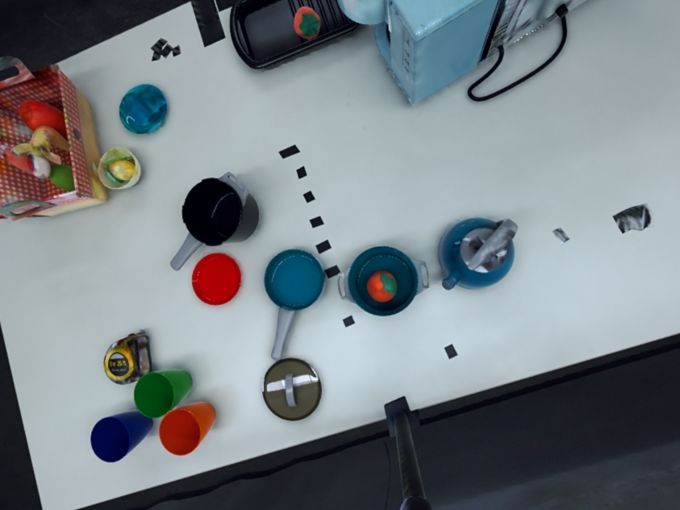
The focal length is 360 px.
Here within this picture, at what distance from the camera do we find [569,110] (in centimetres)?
62.6

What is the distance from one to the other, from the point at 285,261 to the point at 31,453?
25.99 inches

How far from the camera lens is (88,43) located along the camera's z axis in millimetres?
1721

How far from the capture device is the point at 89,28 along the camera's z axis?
172.6 cm

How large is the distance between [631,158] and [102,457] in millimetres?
1045

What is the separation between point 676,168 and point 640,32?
0.24 metres

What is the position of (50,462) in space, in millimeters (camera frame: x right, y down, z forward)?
(-584, 420, 735)

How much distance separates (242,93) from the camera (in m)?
0.73

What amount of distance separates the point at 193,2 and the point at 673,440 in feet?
4.44

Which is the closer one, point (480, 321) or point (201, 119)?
point (480, 321)

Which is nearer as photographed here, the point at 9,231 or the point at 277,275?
the point at 277,275

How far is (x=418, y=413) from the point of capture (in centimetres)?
61.7

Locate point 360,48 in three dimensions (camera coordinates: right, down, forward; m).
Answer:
(0.041, -0.395, 0.697)

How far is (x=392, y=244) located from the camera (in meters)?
0.66

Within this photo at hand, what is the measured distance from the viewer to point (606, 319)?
590mm

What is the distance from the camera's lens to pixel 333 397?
0.65 metres
